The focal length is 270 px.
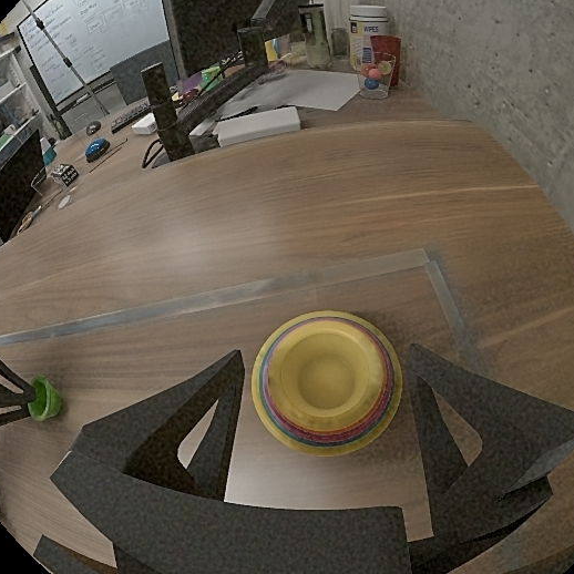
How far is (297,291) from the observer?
22.9cm

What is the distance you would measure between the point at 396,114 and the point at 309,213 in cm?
37.6

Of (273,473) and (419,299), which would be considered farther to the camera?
(419,299)

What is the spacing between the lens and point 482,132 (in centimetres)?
30.9

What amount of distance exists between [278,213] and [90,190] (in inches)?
21.17

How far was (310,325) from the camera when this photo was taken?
0.138 metres

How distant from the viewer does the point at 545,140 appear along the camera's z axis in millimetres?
203

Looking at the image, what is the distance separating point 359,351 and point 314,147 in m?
0.292

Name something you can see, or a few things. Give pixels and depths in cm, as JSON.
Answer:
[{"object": "laptop", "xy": [16, 182], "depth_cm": 49.4}, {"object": "small yellow stacking cup", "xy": [319, 390], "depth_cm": 14.6}, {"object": "green stacking cup", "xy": [38, 410], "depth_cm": 19.1}, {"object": "white paper sheet", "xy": [309, 91], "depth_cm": 53.6}, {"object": "teal stacking cup", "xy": [349, 440], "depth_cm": 12.3}]

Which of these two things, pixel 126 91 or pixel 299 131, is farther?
pixel 126 91

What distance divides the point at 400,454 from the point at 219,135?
1.582ft

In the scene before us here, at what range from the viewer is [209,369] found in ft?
0.297

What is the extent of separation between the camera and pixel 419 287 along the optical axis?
211 millimetres

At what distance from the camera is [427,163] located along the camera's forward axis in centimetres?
28.4

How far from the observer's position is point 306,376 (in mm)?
151

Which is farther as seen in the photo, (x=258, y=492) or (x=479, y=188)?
(x=479, y=188)

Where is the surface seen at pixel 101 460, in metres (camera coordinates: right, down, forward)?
(-0.038, 0.036, 0.039)

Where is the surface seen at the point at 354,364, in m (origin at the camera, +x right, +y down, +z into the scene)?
(0.036, 0.043, 0.143)
